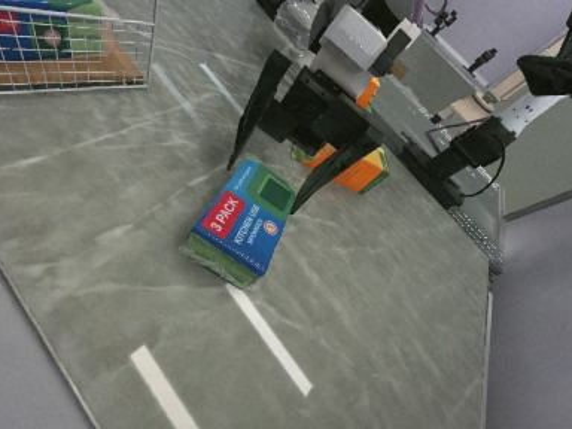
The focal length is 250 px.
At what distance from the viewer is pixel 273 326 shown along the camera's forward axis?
258 mm

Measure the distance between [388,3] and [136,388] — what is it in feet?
1.265

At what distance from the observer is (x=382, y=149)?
1.525 feet

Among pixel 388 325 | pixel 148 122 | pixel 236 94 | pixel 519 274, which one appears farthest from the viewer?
pixel 519 274

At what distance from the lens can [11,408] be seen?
7.1 centimetres

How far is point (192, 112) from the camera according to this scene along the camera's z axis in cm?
34.8

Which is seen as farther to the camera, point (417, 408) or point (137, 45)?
point (137, 45)

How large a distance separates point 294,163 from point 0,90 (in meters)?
0.360

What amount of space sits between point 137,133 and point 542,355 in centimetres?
66.1

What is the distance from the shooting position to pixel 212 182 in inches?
12.02

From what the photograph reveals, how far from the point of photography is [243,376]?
220 millimetres

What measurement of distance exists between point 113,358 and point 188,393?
0.065 metres

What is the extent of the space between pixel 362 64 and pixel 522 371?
511 millimetres

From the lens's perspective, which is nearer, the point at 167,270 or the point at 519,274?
the point at 167,270

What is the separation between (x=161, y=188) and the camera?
26.3 cm

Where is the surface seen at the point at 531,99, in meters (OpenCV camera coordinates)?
(0.501, -0.242, 0.573)

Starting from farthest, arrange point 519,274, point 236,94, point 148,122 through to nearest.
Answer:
point 519,274 > point 236,94 > point 148,122

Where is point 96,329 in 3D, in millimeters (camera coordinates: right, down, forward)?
(-149, 89, 176)

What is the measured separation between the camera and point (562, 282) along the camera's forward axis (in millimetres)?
520

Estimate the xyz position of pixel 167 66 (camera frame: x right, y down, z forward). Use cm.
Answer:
(-18.9, -23.2, 36.7)

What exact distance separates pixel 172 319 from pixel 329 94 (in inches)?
10.09

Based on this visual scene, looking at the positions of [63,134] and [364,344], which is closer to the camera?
[63,134]

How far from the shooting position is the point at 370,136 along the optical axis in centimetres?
24.6
